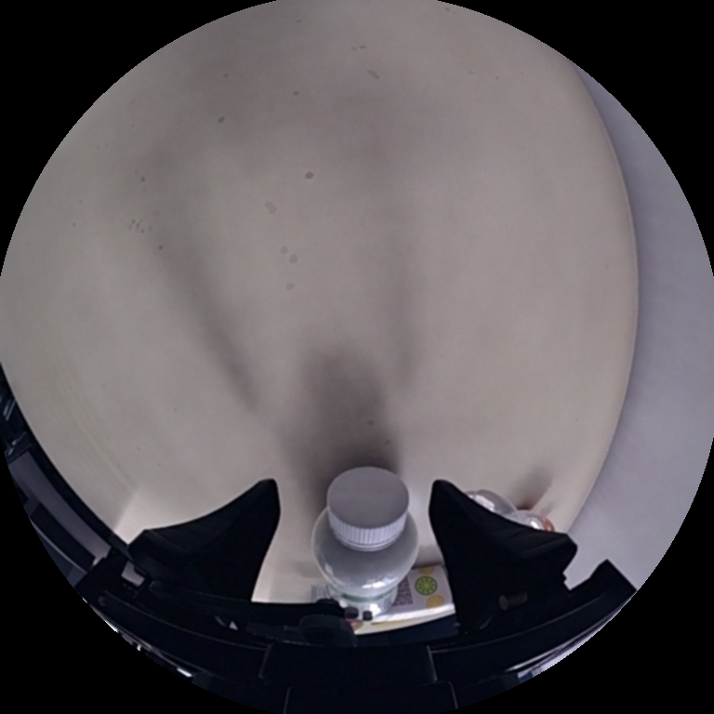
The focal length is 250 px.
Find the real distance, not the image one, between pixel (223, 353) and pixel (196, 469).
About 0.091 m

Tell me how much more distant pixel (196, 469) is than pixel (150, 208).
About 0.055 m

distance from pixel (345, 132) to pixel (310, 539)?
About 0.266 m

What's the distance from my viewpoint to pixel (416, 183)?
About 0.089 m

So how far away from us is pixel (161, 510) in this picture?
About 0.151 m

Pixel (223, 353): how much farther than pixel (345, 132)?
About 0.030 m

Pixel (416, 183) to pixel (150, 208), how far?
About 0.127 m

